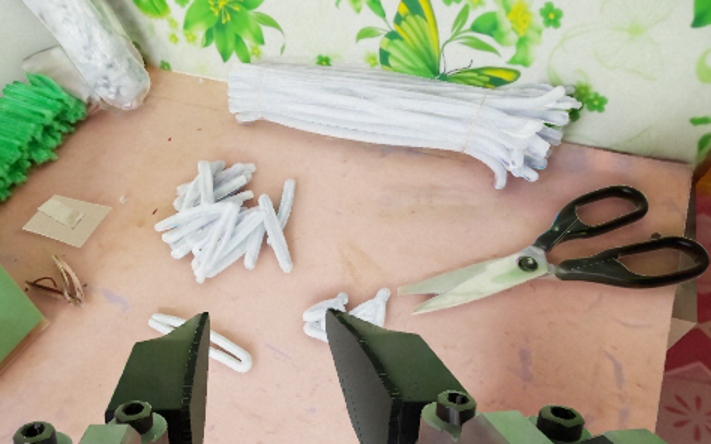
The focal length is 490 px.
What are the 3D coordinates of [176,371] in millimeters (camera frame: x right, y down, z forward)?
(-33, 27, 80)

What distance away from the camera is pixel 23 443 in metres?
0.051

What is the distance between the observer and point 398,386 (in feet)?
0.270

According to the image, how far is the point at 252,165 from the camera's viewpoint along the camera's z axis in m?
0.495

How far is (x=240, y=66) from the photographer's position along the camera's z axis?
1.732 ft

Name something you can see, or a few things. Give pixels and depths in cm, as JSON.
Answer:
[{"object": "black handled scissors", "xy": [512, 270], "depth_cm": 41.2}]

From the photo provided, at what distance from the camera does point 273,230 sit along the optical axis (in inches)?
16.69

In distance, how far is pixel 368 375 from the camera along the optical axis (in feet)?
0.299

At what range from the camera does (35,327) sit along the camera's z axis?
1.122ft

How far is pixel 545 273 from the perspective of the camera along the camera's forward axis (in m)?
0.411
